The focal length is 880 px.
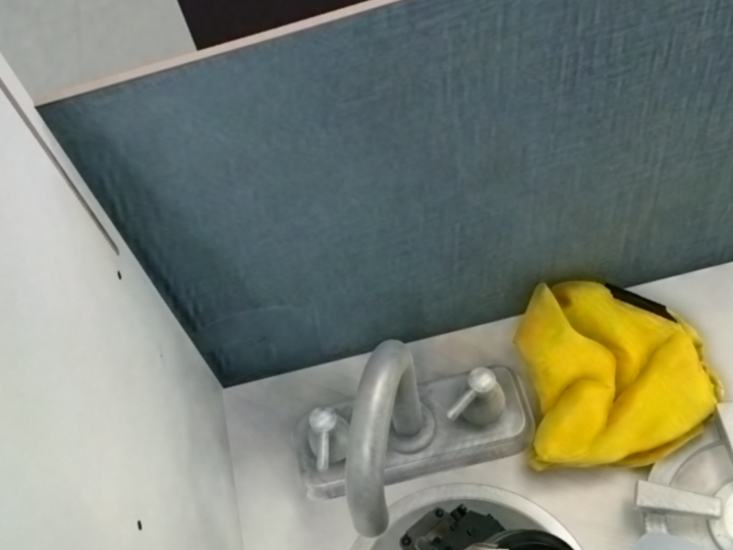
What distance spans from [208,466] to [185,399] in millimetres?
45

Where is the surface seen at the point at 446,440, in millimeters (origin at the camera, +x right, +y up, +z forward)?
(51, -106, 565)

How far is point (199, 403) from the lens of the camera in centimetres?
53.3

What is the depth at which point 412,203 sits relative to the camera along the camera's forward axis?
0.479 m

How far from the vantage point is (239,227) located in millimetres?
464

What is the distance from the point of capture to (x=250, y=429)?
1.967 ft

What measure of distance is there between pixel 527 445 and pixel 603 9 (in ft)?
0.952

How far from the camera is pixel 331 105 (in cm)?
40.0

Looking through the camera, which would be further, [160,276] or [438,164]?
[160,276]

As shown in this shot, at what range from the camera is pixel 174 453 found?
447 mm

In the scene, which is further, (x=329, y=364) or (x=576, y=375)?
(x=329, y=364)

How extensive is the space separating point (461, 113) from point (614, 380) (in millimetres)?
218

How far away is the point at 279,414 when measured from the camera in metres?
0.603

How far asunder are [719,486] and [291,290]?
28.6cm

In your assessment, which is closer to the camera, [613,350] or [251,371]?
[613,350]

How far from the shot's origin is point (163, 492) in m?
0.410

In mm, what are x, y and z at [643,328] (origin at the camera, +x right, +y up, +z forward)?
(176, -34, 569)

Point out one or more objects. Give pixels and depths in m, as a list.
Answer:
- spout [364, 501]: 0.427 m
- tap handle [330, 433]: 0.535 m
- yellow cloth [627, 392]: 0.549 m
